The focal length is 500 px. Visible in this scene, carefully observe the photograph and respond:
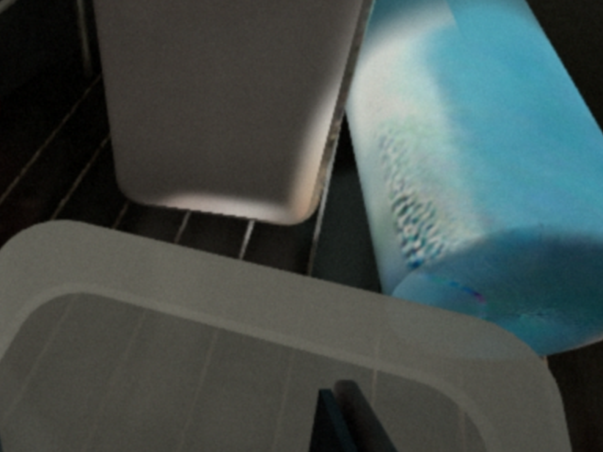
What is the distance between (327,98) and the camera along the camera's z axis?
183mm

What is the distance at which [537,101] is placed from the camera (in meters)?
0.182

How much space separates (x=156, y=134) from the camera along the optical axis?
0.191 meters

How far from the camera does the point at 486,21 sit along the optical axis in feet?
0.697

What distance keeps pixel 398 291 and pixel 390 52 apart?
0.339 ft

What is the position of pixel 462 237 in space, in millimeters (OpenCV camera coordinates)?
(38, 4, 154)

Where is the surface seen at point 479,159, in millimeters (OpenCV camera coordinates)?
(46, -18, 167)

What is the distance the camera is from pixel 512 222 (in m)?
0.151

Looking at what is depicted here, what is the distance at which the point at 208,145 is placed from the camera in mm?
195

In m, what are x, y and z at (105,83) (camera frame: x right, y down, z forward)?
(-0.077, -0.053, 0.176)

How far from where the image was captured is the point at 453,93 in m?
0.188

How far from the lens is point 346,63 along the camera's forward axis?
0.174 metres

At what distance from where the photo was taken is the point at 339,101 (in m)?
0.184
